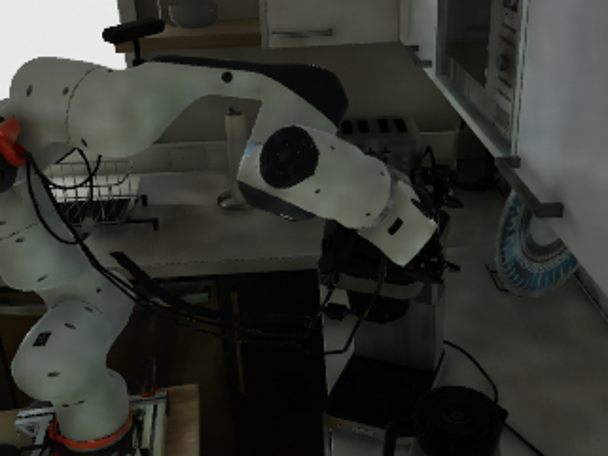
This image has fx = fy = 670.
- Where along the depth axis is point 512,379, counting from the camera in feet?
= 4.4
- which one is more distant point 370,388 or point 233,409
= point 233,409
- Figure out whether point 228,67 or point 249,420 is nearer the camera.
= point 228,67
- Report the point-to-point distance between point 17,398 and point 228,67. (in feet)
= 5.1
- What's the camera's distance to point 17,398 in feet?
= 6.6
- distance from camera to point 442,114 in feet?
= 7.7
